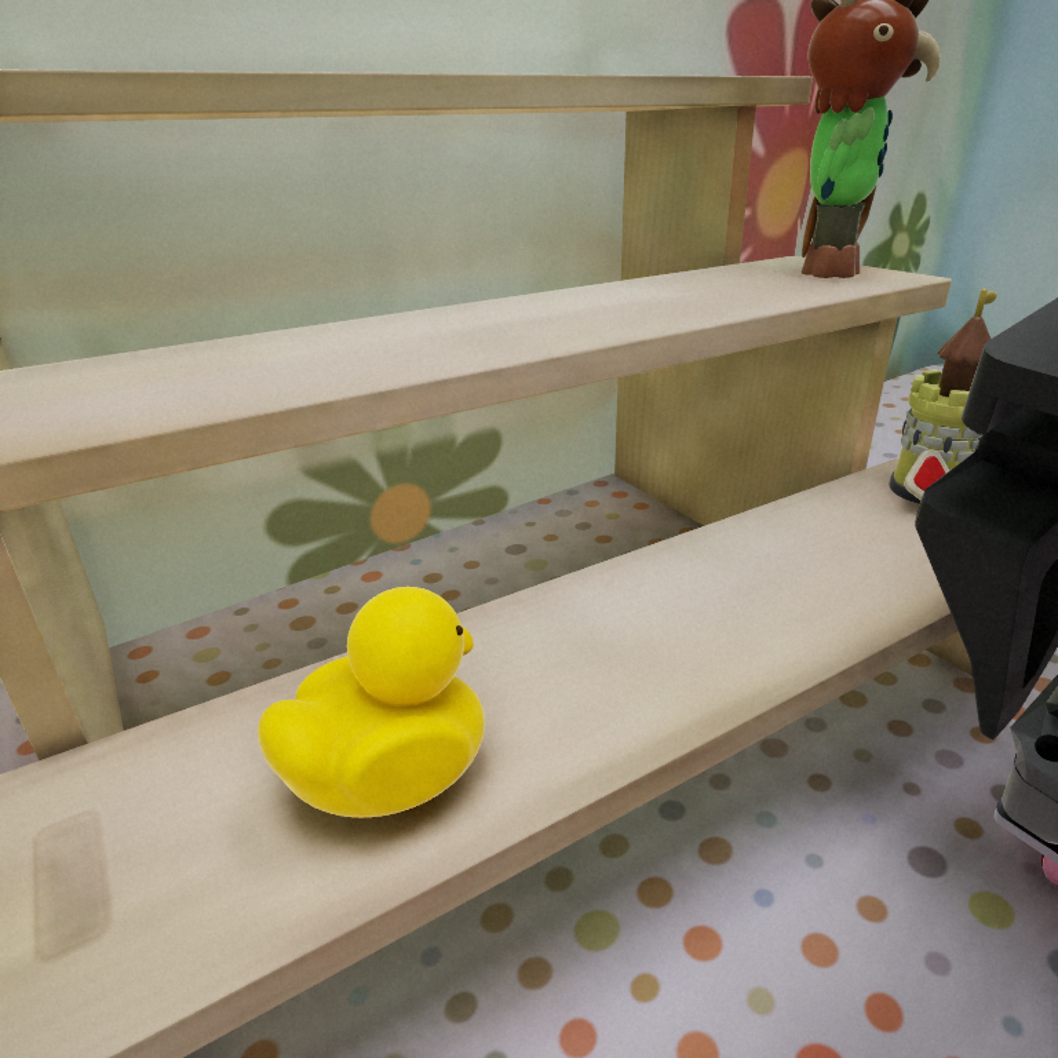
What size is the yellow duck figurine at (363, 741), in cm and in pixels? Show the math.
Physical span ≈ 3.8 cm
Edge pixels: (307, 803), (468, 630)
Span in pixels = √((468 - 307)² + (803 - 630)²) = 236 px
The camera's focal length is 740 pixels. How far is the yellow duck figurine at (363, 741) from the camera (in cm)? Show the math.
Distance = focal length × physical span / span in pixels = 740 × 3.8 / 236 = 11.9 cm
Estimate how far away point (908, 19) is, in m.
0.210
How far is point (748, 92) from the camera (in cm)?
24.9
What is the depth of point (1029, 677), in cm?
17.3
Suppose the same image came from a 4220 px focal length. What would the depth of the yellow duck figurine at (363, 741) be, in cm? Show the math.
Distance = focal length × physical span / span in pixels = 4220 × 3.8 / 236 = 67.9 cm
